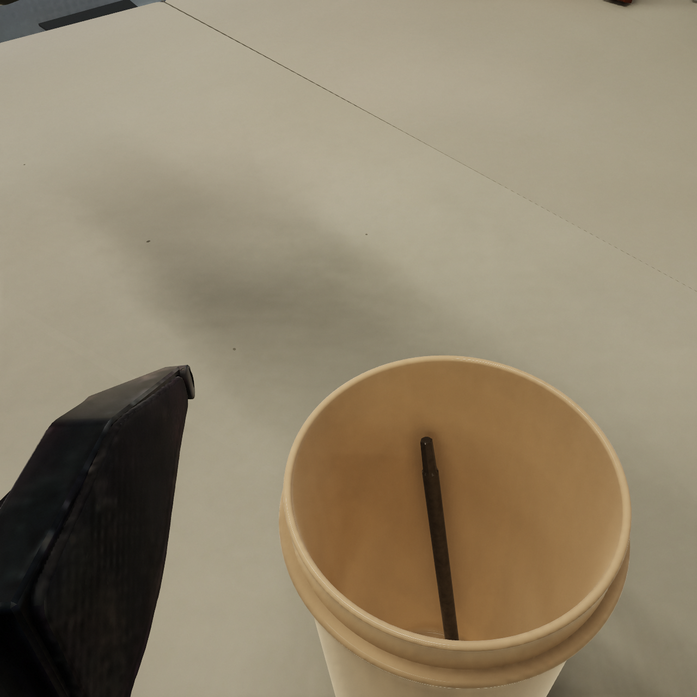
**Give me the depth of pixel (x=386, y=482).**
15.1 cm

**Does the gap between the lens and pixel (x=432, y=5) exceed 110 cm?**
Nope

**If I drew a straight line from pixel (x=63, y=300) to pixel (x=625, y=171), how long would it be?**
32.1 cm

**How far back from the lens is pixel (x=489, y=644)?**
8.9 cm

